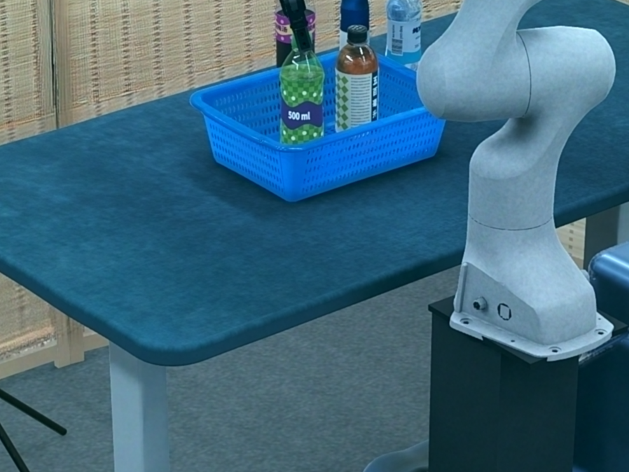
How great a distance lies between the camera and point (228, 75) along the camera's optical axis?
4.468 meters

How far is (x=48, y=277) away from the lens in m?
3.142

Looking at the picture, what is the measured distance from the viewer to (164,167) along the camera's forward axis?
3.470m

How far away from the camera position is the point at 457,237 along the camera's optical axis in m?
3.251

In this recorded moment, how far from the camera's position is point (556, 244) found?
2985 millimetres

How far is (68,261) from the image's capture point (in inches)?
125.42

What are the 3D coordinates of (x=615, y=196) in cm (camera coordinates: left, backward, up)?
(-44.4, -339.7, 5.9)

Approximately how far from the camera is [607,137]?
3.572m

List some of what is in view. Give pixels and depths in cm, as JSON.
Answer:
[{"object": "blue basket", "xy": [247, 149], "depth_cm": 338.1}, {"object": "brown tea bottle", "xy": [352, 62], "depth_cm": 343.3}]

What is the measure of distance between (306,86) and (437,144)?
0.241m

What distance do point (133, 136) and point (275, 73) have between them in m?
0.244

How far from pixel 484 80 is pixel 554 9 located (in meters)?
1.271

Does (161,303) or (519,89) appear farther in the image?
(161,303)

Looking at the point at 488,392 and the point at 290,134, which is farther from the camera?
the point at 290,134

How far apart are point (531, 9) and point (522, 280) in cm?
123.7

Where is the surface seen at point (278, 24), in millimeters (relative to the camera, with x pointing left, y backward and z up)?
(56, -3604, 331)

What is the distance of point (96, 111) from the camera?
4357mm

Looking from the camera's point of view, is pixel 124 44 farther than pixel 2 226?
Yes
